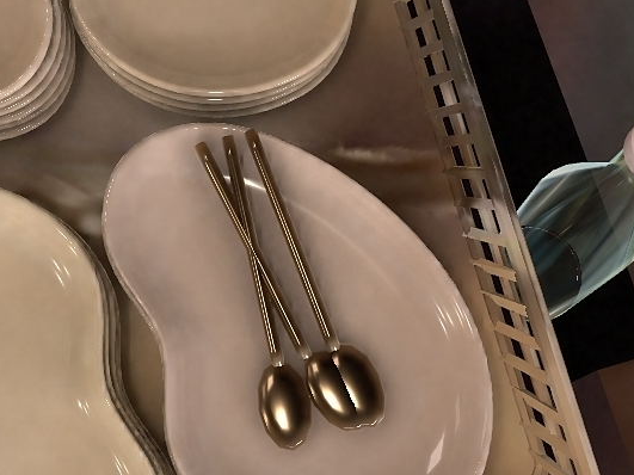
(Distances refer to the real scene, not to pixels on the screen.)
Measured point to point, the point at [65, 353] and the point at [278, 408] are 0.092 m apart.
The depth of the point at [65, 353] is 0.431 m.
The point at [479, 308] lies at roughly 0.482 m from the camera.
